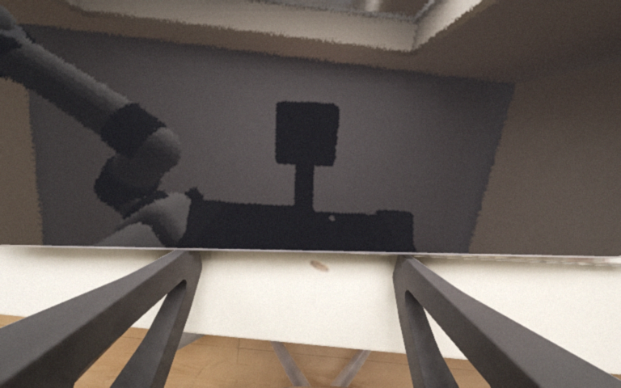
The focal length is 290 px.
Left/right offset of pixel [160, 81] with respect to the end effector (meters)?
Roughly 0.042 m left for pixel [160, 81].
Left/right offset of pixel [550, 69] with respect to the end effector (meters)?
Roughly 0.080 m right for pixel [550, 69].
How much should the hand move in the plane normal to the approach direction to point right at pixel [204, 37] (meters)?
Move the gripper 0.028 m left and 0.079 m up.
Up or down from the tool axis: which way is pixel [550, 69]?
For pointing at pixel [550, 69], the required vertical shift in the end effector's frame is up.
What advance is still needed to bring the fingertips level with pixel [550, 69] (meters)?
Estimated 0.010 m.
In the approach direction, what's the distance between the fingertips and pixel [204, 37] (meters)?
0.011 m or so.
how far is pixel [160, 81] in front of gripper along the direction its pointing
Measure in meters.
Pixel [160, 81]: 0.007 m.
